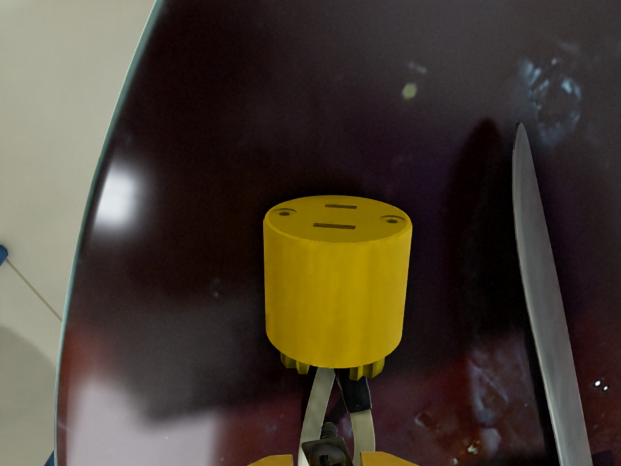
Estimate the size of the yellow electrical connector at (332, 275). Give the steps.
True size ≈ 3.9 cm
Endpoints: (323, 367), (340, 195)
Size in pixels = √((340 − 323)² + (367 − 195)²) = 173 px
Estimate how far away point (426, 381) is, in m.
0.145
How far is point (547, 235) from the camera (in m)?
0.130
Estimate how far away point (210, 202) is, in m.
0.112
